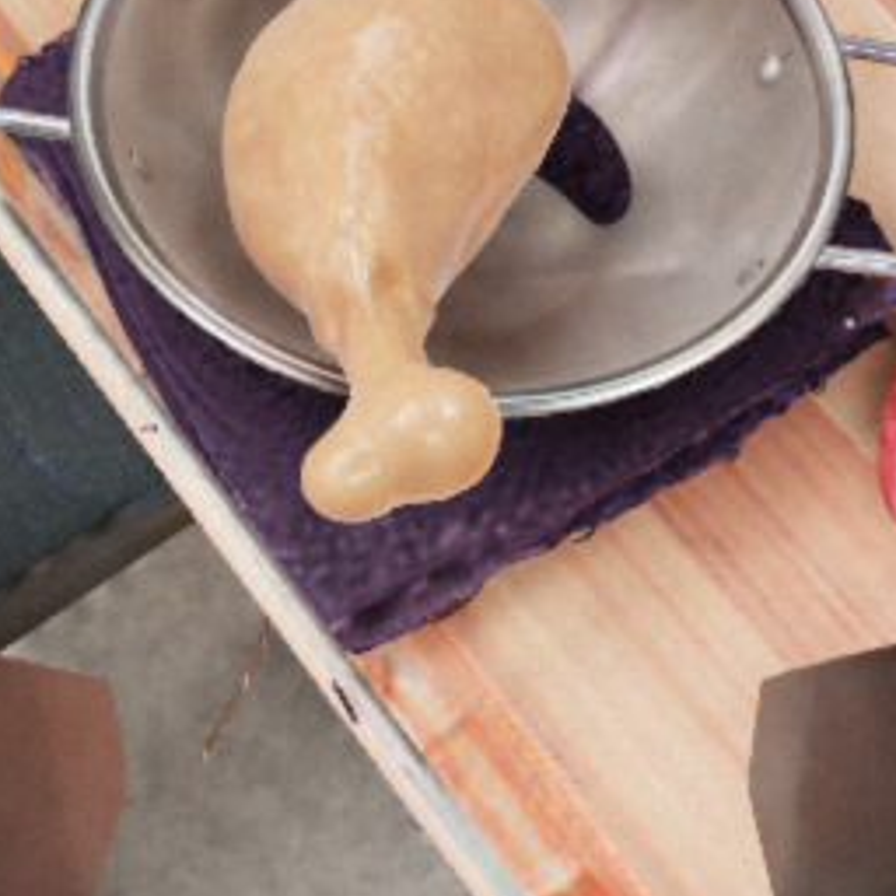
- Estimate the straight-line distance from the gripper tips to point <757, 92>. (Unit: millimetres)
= 121
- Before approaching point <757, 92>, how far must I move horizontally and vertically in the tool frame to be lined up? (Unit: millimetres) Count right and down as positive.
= [43, -22]
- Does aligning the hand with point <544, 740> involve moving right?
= yes
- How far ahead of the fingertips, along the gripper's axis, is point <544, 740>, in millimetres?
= 59
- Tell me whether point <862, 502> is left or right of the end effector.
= right
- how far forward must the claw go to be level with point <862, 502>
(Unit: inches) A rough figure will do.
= 3
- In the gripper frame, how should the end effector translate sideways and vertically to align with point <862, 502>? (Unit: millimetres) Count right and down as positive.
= [60, 32]
